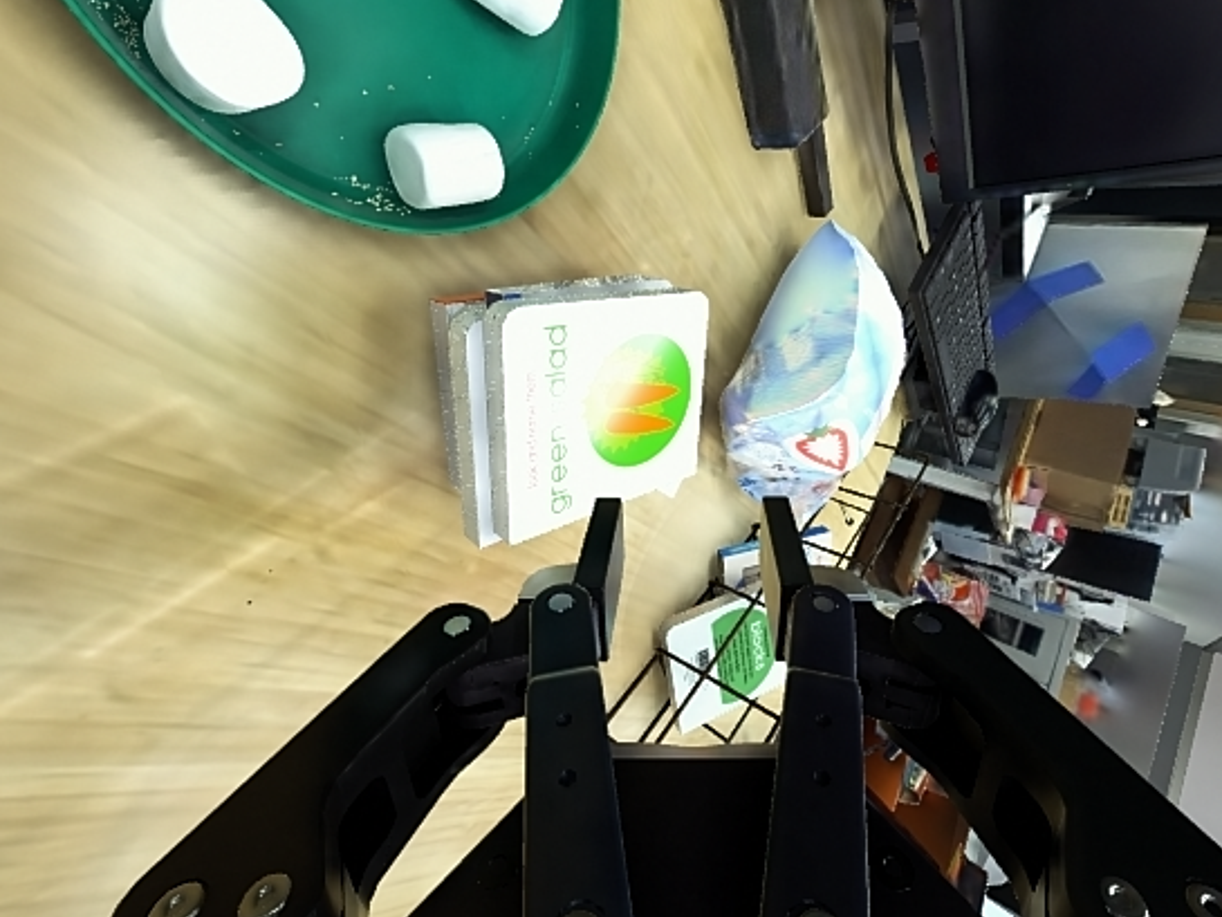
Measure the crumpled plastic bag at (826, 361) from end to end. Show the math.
Actual size ≈ 18.9 cm
Endpoints: (755, 501), (876, 264)
Apparent size = sqrt((876 - 755)^2 + (501 - 264)^2) = 266 px
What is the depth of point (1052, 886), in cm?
7.6
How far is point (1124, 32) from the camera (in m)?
0.345
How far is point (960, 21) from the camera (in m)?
0.362
